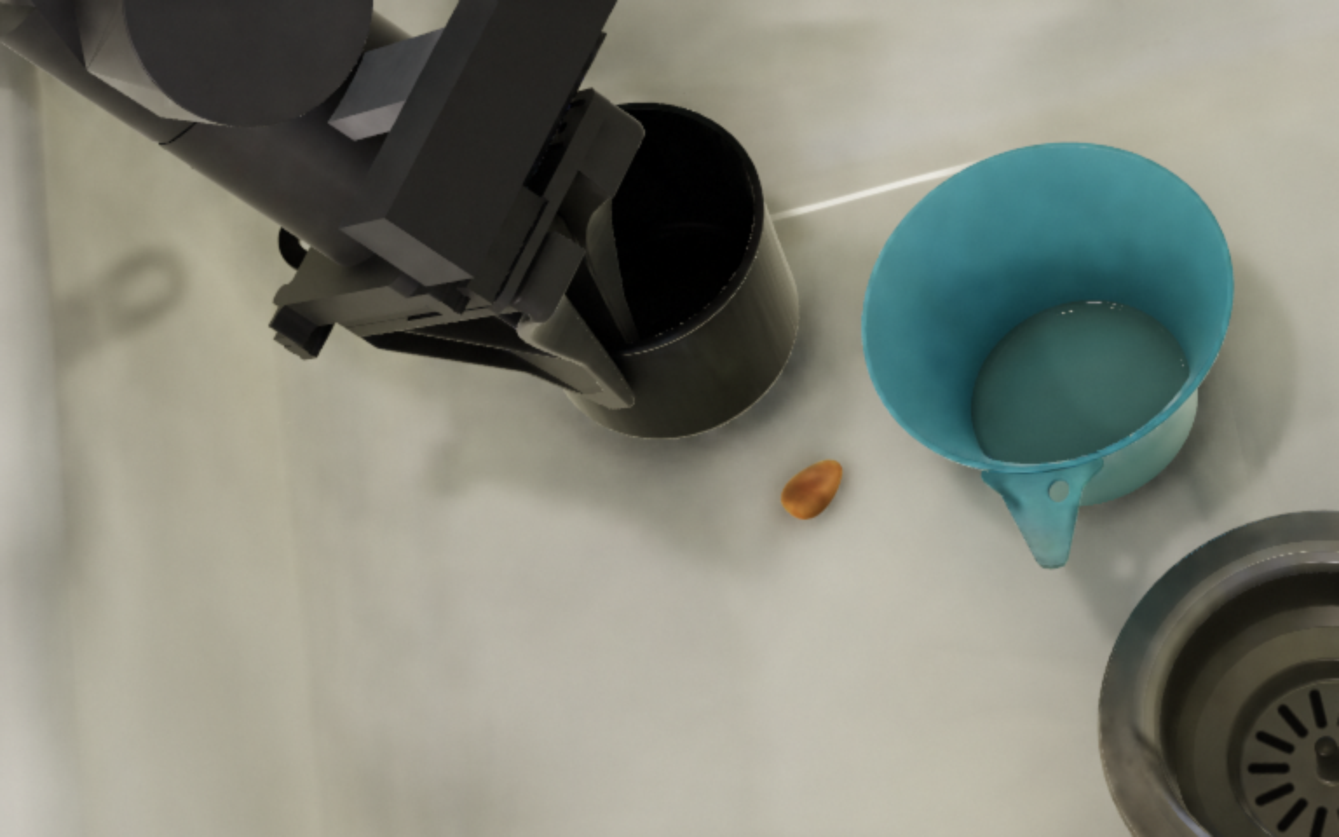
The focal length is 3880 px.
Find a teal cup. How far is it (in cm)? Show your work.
Position in the image: (1099, 255)
Opposite edges: (927, 448), (1190, 187)
Apparent size = √((1190 − 927)² + (448 − 187)²) = 371 px
Actual size ≈ 9.7 cm
Depth = focal length × actual size ÷ apparent size = 3880 × 9.7 ÷ 371 = 101.4 cm
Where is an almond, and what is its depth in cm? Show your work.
Position in the image: (804, 504)
Opposite edges: (789, 512), (838, 463)
Apparent size = √((838 − 789)² + (512 − 463)²) = 69 px
Actual size ≈ 1.9 cm
Depth = focal length × actual size ÷ apparent size = 3880 × 1.9 ÷ 69 = 106.8 cm
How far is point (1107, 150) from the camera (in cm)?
101.8
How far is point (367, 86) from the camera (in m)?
0.913
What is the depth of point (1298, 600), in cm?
103.7
